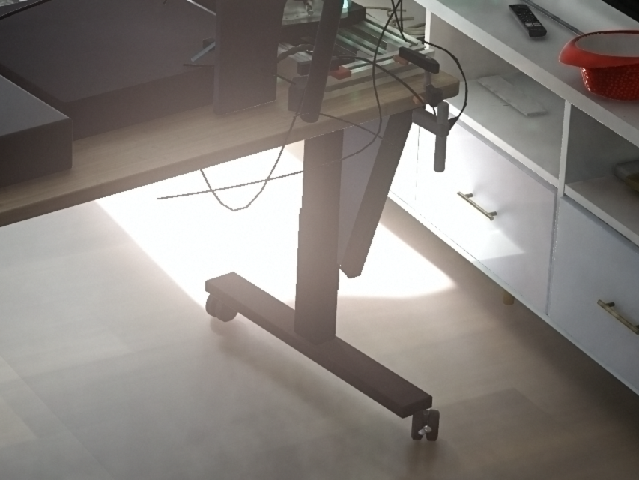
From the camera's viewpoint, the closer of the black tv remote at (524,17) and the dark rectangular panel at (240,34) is the dark rectangular panel.
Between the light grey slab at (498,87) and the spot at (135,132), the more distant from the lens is the light grey slab at (498,87).
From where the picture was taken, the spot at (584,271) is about 477 centimeters away.
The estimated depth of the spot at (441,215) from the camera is 526 centimeters.
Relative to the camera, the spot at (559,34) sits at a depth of 496 centimeters.
